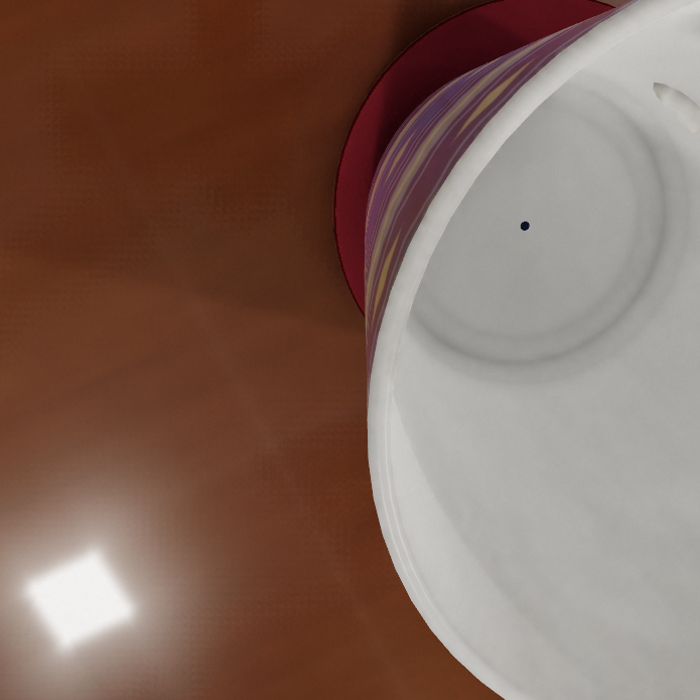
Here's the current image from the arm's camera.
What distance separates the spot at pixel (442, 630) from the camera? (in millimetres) 107
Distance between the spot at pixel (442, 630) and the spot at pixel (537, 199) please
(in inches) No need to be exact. 4
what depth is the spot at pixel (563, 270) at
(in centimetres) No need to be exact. 20
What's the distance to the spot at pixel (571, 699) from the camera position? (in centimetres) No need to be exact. 12
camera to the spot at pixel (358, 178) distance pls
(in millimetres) 195
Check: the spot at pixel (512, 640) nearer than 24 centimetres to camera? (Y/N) Y.
